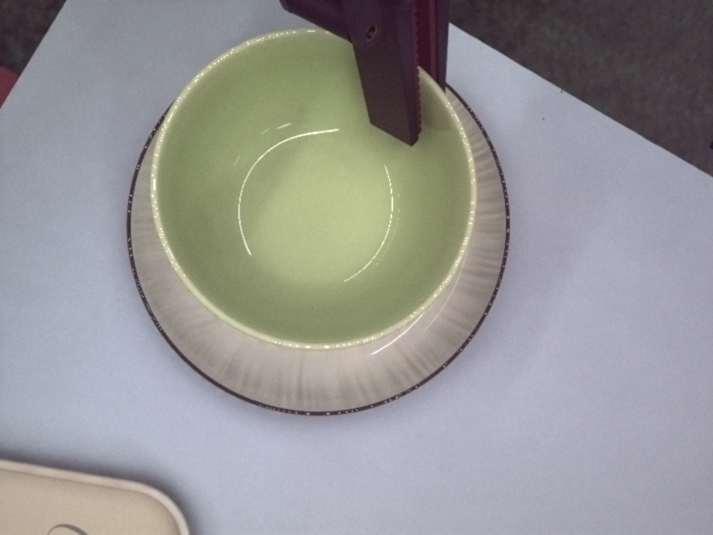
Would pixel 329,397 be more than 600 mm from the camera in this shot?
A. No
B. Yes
A
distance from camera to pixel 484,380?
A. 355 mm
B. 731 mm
A
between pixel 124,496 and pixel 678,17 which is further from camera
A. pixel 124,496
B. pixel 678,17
B
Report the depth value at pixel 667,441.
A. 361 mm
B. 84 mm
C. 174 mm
A
